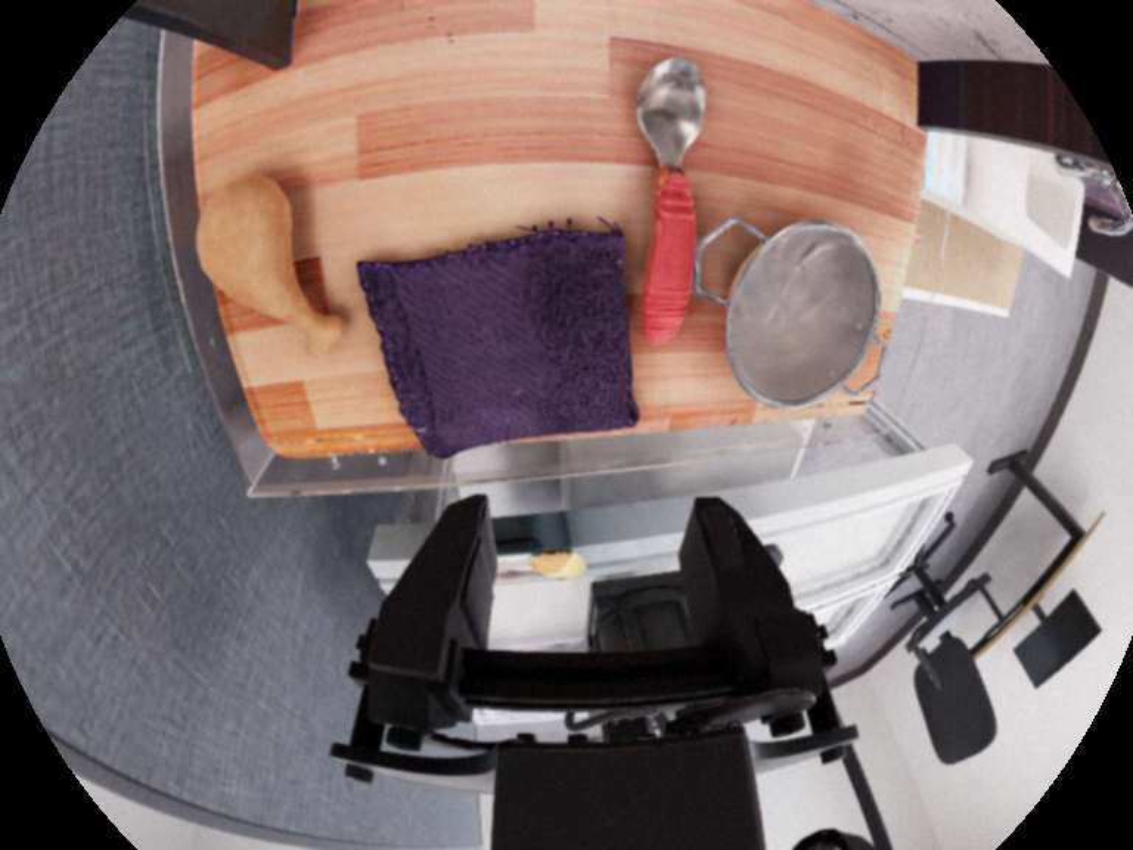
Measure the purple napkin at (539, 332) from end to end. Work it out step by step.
True size ≈ 11.1 cm
Endpoints: (383, 358), (628, 318)
Size in the image = √((628 - 383)² + (358 - 318)²) = 248 px
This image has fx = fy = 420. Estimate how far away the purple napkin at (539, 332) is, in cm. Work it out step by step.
Distance from the camera = focal length × true size / size in the image = 420 × 11.1 / 248 = 18.8 cm
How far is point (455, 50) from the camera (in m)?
0.113
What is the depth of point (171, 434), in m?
0.169
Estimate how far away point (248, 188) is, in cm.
10.8
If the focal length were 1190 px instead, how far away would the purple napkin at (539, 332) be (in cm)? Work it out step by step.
Distance from the camera = focal length × true size / size in the image = 1190 × 11.1 / 248 = 53.3 cm
